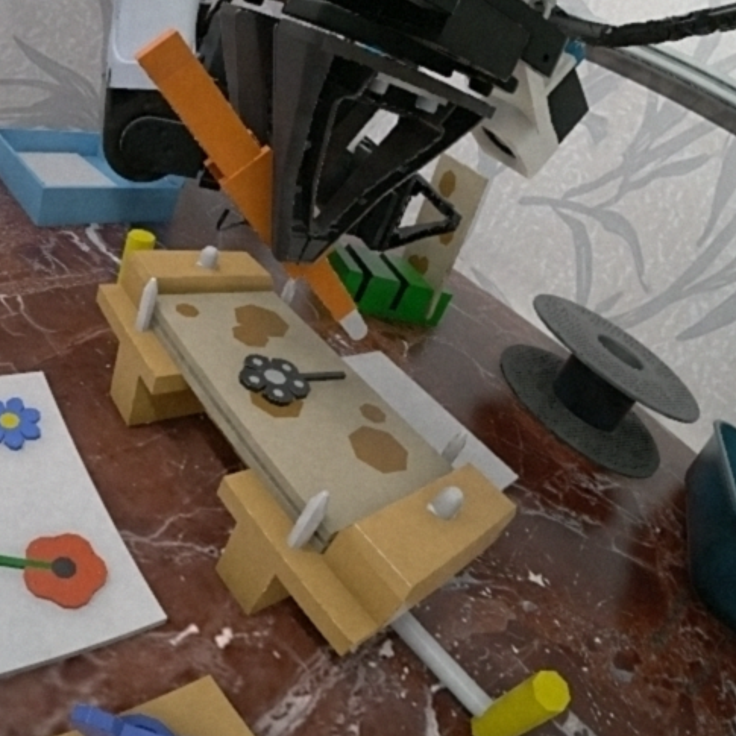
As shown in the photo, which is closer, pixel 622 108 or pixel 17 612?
pixel 17 612

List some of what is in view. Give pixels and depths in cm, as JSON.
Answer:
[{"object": "dark grey round spool", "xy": [621, 378], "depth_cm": 39.2}, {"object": "tweezers", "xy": [210, 113], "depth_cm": 12.4}, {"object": "white rectangular sheet", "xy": [14, 624], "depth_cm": 12.8}, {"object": "flower press", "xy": [392, 554], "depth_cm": 15.4}]

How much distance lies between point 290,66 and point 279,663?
0.19 m

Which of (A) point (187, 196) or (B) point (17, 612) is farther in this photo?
(A) point (187, 196)

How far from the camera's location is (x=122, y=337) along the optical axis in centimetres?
22.2

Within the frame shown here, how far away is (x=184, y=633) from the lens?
0.16 m

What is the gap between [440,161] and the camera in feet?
1.51

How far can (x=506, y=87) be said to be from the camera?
0.429 feet

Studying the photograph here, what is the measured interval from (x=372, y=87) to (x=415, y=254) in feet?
1.26

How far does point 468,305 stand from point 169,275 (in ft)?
1.37

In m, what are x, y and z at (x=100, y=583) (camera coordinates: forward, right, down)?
(0.156, -0.090, 0.078)

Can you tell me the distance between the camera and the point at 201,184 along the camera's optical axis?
1.156 feet

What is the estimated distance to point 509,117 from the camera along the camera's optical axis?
0.18 m

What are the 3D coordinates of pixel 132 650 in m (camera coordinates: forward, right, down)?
(0.149, -0.077, 0.100)

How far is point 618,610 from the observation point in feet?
0.88

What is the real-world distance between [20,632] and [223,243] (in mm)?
382

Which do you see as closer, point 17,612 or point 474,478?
point 17,612

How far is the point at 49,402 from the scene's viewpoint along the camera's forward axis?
0.21m
